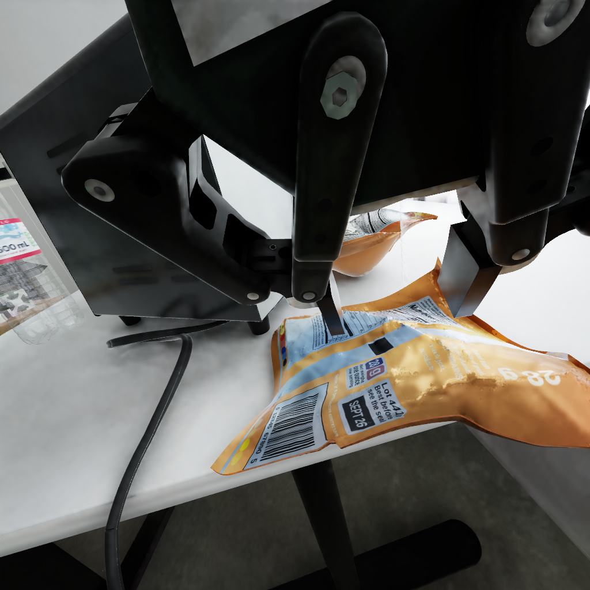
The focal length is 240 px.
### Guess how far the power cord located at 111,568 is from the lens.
I'd estimate 0.097 m.

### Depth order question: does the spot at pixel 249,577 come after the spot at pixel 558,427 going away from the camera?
yes

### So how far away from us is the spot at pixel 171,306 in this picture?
About 0.213 m from the camera.

